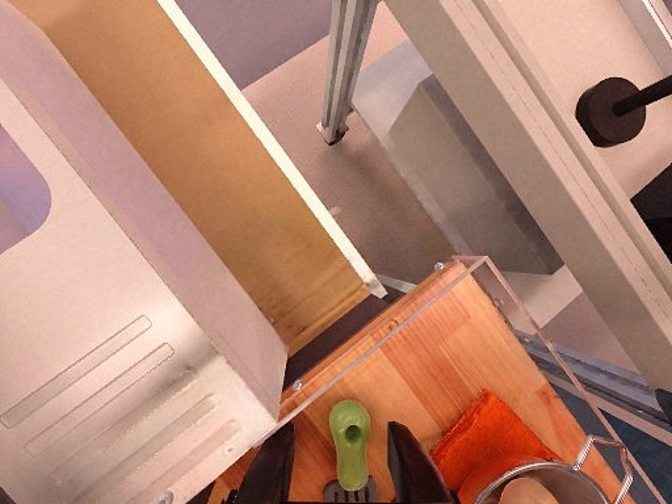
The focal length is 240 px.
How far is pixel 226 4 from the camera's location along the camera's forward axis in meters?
0.643

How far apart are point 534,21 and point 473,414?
33.7cm

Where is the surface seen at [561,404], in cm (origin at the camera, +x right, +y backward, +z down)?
(15.3, -16.4, 10.4)

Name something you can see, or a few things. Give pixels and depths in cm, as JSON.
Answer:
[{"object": "spatula", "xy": [353, 471], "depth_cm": 13.0}]

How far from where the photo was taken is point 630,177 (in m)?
0.231

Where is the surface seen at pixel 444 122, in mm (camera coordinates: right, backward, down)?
(157, -351, -188)

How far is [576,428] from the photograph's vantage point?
0.542 ft

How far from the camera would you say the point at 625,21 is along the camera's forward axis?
0.233 m

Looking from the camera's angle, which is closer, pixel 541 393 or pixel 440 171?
pixel 541 393

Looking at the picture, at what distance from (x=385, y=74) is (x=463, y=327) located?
528mm

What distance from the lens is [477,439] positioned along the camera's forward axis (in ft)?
0.495

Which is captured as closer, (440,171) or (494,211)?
(494,211)

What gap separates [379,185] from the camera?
68.2 centimetres

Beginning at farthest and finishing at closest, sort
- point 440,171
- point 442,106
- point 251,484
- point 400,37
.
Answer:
point 400,37, point 440,171, point 442,106, point 251,484

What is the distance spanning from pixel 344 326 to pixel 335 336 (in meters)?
0.012

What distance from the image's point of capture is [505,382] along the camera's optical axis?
0.525 ft

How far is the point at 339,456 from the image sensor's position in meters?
0.132
